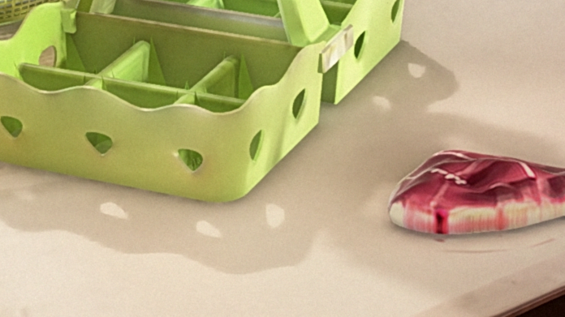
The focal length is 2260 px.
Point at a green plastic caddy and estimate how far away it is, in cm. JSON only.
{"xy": [133, 110], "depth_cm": 137.0}
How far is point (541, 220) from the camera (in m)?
1.334
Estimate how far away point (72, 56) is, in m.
1.533
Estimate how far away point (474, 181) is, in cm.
134.4
